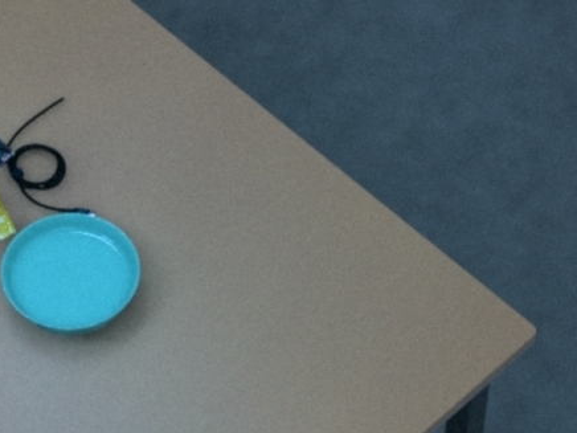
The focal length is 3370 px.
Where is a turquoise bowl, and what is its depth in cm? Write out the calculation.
Location: (58, 282)
Endpoints: (23, 229), (117, 314)
Size in pixels = sqrt((117 - 23)^2 + (314 - 229)^2) = 127 px
True size ≈ 17.8 cm
Depth = focal length * true size / size in pixels = 3370 * 17.8 / 127 = 472.3 cm
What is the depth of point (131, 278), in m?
4.502
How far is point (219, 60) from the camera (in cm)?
567.3
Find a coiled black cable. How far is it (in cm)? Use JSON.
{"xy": [17, 174], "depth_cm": 462.1}
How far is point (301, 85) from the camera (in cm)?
564.0
